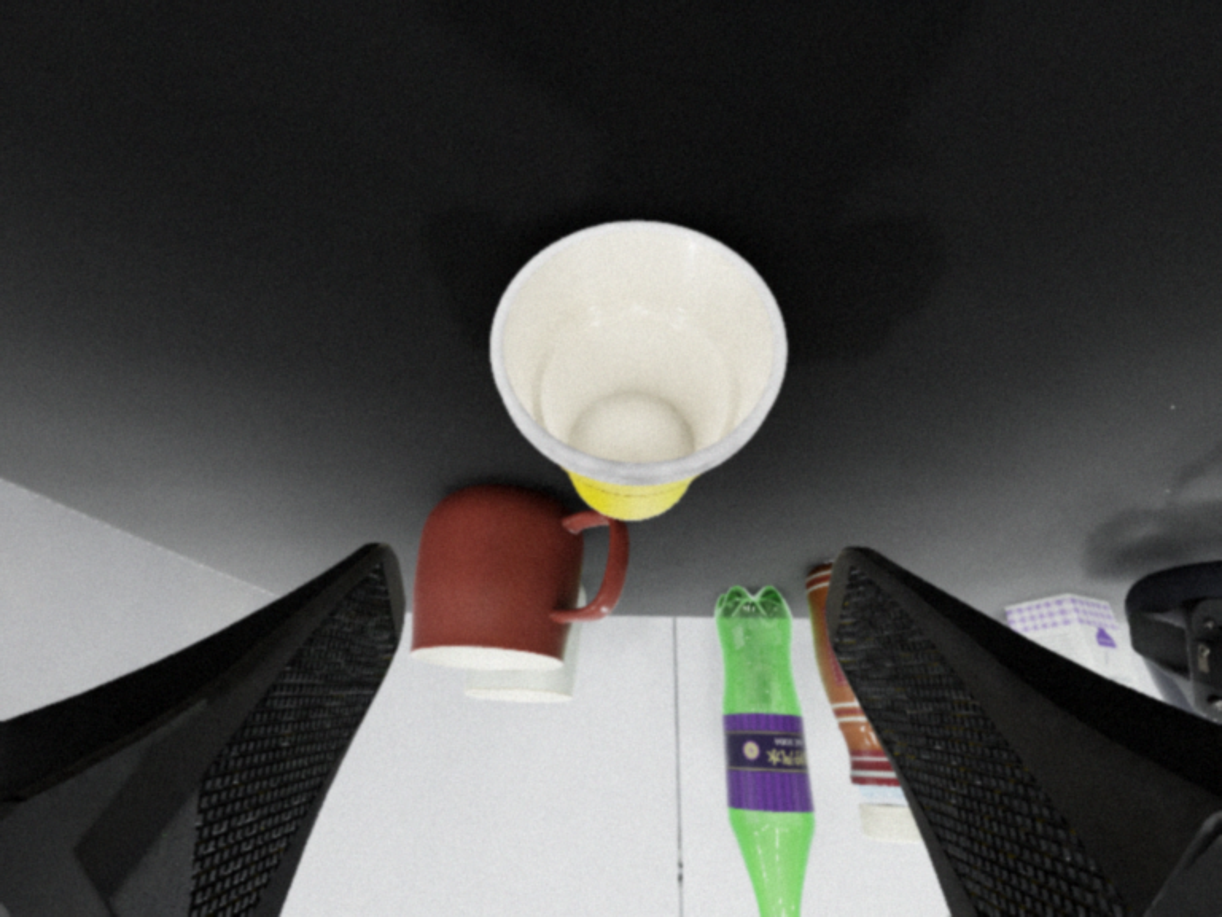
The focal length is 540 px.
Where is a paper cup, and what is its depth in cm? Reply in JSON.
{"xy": [568, 349], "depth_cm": 17.6}
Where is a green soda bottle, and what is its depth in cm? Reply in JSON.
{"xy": [759, 663], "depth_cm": 41.6}
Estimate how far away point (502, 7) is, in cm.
10.9
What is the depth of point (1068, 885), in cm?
5.7
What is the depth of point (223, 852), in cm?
6.6
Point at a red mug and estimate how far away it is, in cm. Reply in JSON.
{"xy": [478, 569], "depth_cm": 26.2}
